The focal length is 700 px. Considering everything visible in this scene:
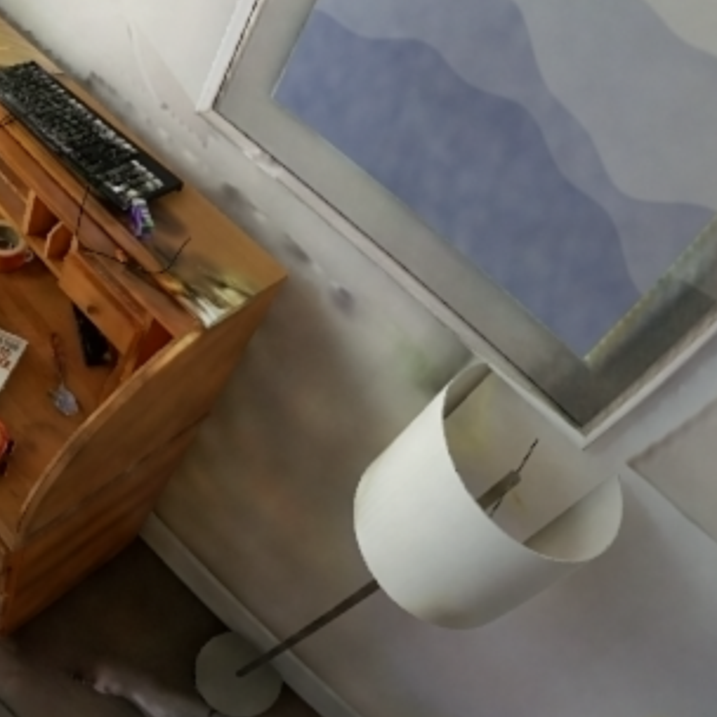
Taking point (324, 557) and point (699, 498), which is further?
point (324, 557)

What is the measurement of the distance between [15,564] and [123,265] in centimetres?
63.3

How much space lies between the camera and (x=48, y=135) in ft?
3.491

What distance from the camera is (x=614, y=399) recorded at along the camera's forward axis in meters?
0.979

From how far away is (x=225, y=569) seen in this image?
1776 mm

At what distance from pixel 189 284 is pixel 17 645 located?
119.3 centimetres

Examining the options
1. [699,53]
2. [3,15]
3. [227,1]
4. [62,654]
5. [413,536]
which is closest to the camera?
[699,53]

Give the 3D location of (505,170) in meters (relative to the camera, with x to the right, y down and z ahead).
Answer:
(0.206, -0.249, 0.912)

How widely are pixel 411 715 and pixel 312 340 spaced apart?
1.052 metres

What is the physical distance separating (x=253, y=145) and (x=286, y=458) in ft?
2.143

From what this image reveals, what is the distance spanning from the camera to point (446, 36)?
86.1 cm

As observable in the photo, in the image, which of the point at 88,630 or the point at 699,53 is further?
the point at 88,630

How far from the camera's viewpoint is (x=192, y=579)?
187.1 centimetres

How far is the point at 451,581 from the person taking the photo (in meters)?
0.930

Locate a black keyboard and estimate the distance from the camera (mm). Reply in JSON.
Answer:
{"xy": [126, 168], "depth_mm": 1091}

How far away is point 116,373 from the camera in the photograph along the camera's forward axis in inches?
53.08

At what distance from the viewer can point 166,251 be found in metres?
1.048

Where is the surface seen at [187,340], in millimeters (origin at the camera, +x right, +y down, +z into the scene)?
(-255, -25, 1019)
